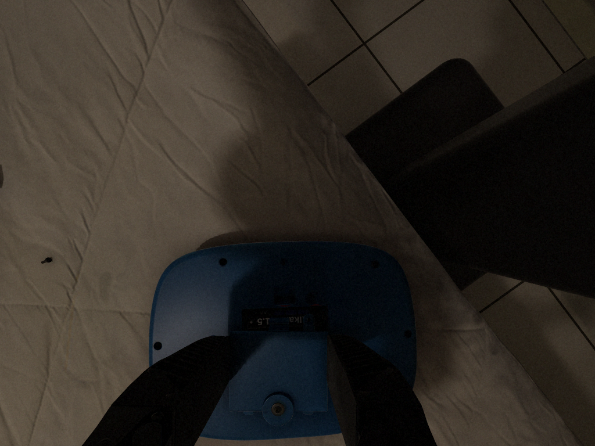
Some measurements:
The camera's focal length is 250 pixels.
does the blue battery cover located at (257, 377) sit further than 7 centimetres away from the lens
Yes
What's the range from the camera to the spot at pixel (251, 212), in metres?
Its depth is about 0.198 metres.
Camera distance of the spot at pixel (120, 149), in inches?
Approximately 7.7 inches.
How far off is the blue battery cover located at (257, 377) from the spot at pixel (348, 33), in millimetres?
Close to 1020 millimetres.
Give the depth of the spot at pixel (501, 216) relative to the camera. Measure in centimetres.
Somewhere near 23.7 centimetres.
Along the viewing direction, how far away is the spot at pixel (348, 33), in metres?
The spot at pixel (348, 33) sits about 0.838 metres away.
